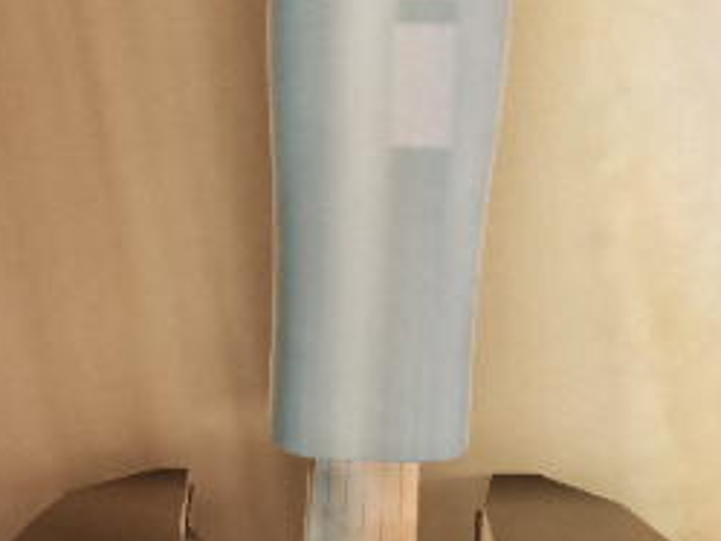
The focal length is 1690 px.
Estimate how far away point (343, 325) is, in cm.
11.4
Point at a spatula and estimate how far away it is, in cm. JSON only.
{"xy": [403, 290], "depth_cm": 11.3}
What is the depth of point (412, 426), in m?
0.116
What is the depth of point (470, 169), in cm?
11.2
